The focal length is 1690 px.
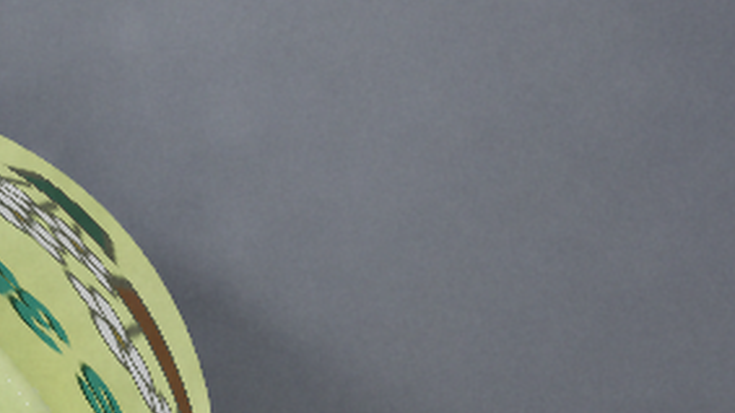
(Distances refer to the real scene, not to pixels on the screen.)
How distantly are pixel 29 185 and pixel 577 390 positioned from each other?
12.0 cm

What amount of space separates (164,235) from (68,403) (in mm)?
148

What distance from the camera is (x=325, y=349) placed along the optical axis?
0.829 ft

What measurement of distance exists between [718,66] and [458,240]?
0.046m

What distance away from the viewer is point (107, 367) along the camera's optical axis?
12.4 centimetres

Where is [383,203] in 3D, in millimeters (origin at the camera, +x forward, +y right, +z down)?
(251, 2, 0)

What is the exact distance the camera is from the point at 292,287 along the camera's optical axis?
251mm

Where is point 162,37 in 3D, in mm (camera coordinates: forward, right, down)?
(247, -30, -25)

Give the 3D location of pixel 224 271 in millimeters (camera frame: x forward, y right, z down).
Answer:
(251, -21, 10)

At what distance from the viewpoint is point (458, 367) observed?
254mm

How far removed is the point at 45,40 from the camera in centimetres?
24.6

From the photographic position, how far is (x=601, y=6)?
25.1 centimetres

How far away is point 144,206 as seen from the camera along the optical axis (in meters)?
0.249

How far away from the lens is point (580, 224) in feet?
0.832

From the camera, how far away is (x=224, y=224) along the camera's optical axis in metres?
0.250
